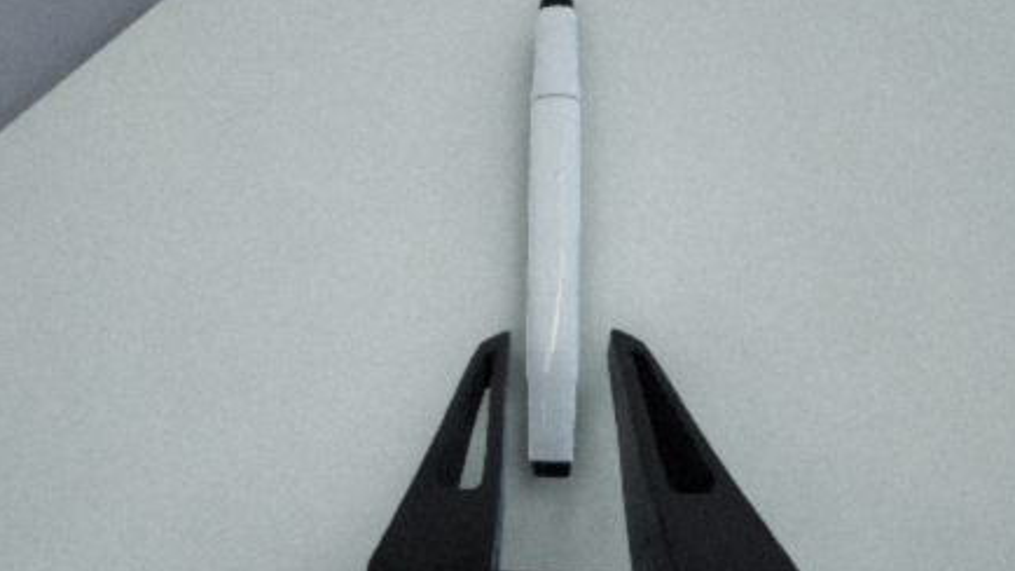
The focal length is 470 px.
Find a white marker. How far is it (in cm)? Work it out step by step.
Pixel: (562, 223)
Opposite edges: (551, 350), (556, 94)
Apparent span = sqrt((556 - 551)^2 + (350 - 94)^2) = 256 px
Real span: about 7.9 cm
Distance = focal length * real span / apparent span = 470 * 7.9 / 256 = 14.5 cm
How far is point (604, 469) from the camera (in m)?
0.145
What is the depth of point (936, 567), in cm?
13.7
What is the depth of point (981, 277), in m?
0.145
